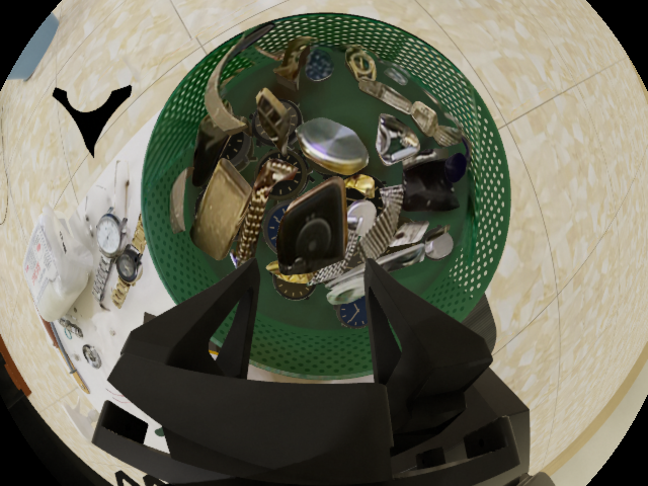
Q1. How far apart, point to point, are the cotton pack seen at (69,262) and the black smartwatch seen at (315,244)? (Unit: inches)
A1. around 10 inches

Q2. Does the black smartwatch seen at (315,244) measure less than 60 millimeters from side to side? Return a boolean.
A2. true

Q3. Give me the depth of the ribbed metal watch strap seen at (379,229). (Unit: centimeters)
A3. around 16 centimeters

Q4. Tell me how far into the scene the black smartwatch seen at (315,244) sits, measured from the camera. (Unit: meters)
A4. around 0.15 meters

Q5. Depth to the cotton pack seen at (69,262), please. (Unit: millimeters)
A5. around 151 millimeters

